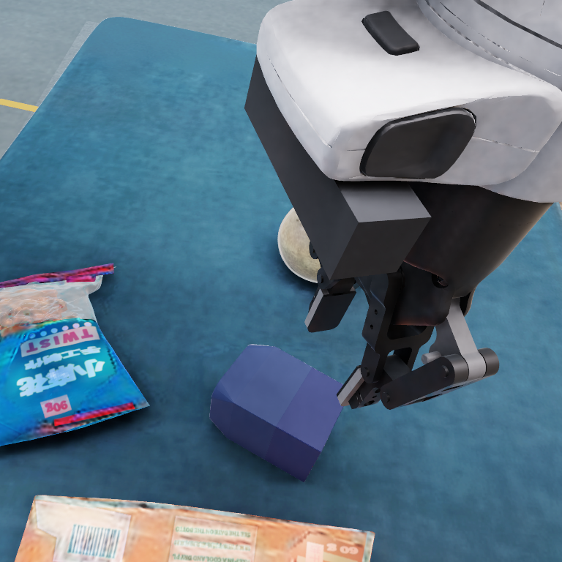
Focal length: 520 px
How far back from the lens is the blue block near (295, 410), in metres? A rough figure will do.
0.39
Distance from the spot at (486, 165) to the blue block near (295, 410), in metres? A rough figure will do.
0.28
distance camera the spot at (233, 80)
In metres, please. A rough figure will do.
0.78
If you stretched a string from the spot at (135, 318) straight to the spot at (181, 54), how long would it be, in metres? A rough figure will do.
0.49
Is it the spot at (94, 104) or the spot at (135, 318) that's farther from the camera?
spot at (94, 104)
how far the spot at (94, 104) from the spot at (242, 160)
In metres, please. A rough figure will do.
0.22
